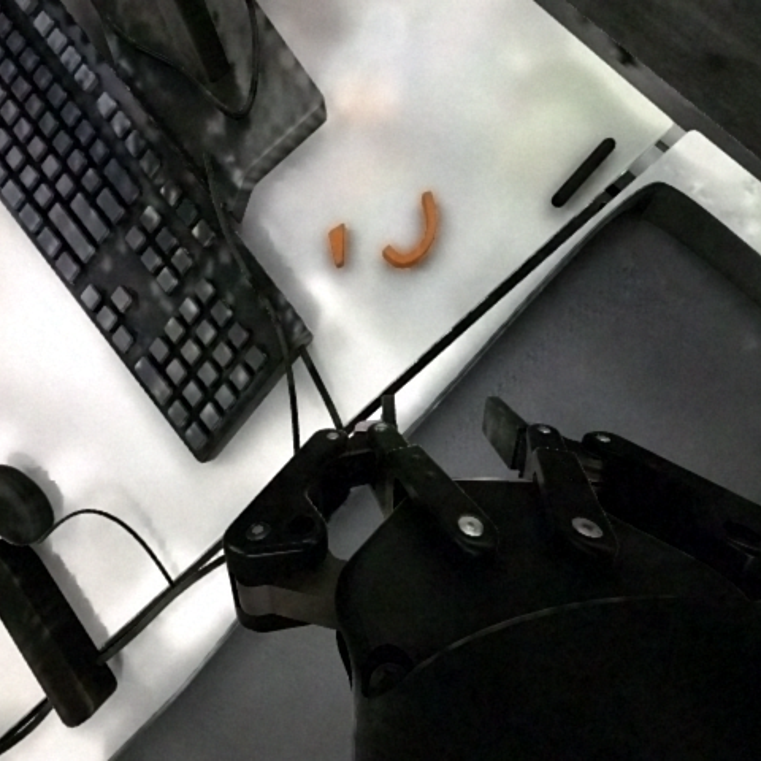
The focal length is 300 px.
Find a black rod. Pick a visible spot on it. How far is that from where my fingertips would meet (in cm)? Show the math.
Where the fingertips would meet: pixel (439, 412), depth: about 16.9 cm
Black rod: pixel (568, 191), depth: about 24.1 cm
Ahead = object depth - fingertip depth = 24.1 - 16.9 = 7.2 cm
Right of the fingertips: about 12.1 cm
Down from the fingertips: about -16.9 cm
Total distance = sqrt(ahead^2 + right^2 + down^2) = sqrt(7.2^2 + 12.1^2 + (-16.9)^2) = 22.0 cm
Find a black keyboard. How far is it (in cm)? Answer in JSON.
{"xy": [184, 311], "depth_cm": 22.1}
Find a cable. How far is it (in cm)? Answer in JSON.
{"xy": [224, 225], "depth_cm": 21.3}
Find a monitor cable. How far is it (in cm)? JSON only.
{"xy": [210, 99], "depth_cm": 24.5}
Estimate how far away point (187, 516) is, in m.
0.237
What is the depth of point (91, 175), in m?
0.234
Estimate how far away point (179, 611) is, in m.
0.230
